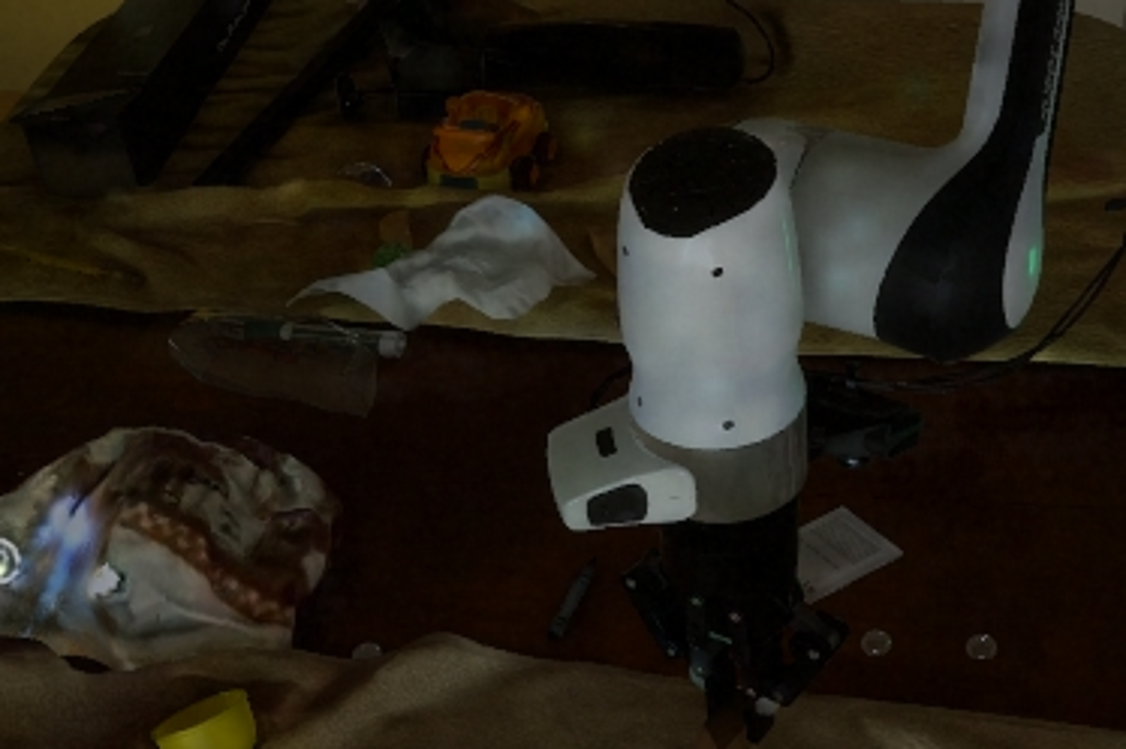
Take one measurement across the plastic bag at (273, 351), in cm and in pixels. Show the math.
Physical size: about 15.8 cm
Opposite edges: (172, 332), (375, 372)
Size in the image = sqrt((375 - 172)^2 + (372 - 332)^2) = 207 px
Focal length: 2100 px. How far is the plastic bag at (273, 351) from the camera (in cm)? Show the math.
Depth = focal length * physical size / size in the image = 2100 * 15.8 / 207 = 160.3 cm
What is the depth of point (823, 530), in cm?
137.6
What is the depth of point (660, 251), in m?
0.945
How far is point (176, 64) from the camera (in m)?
1.807
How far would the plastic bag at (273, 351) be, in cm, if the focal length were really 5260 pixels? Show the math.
Depth = focal length * physical size / size in the image = 5260 * 15.8 / 207 = 401.5 cm
